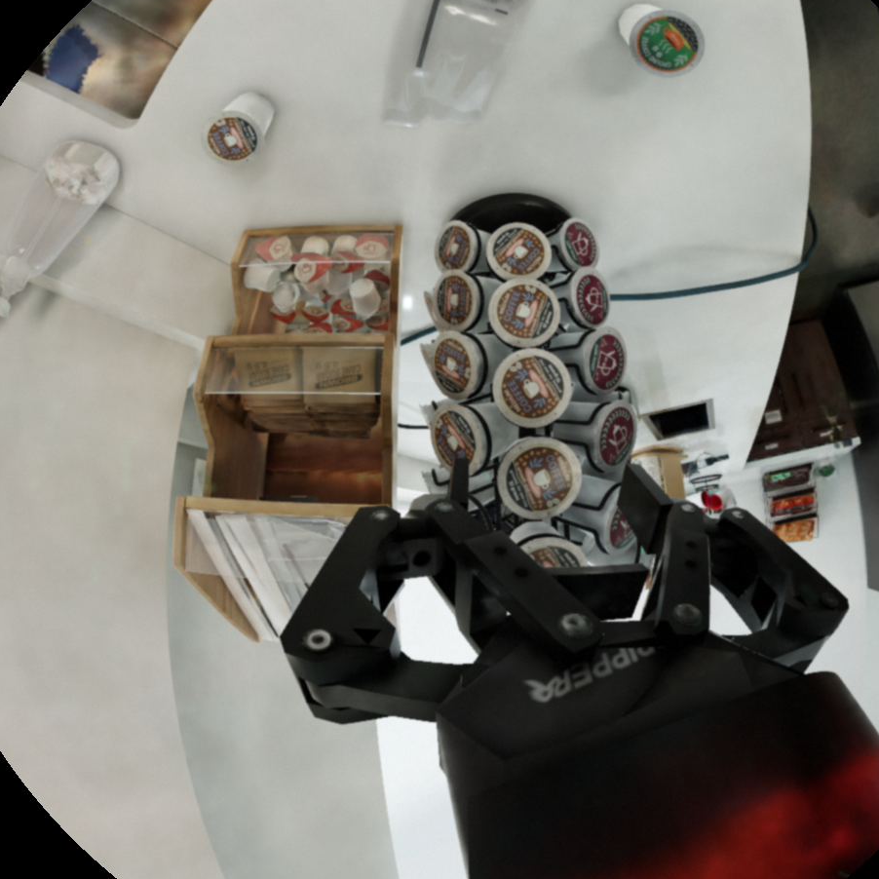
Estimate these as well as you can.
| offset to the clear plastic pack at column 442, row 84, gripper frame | 5 centimetres to the left, 24 centimetres up, 13 centimetres forward |
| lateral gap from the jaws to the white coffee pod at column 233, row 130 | 19 centimetres to the left |
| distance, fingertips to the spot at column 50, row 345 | 43 centimetres |
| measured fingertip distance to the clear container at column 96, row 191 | 42 centimetres |
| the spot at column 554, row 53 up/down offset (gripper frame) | 26 centimetres up |
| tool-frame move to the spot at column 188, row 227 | 33 centimetres to the left, 17 centimetres up, 21 centimetres forward |
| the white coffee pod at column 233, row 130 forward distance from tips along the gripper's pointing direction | 9 centimetres |
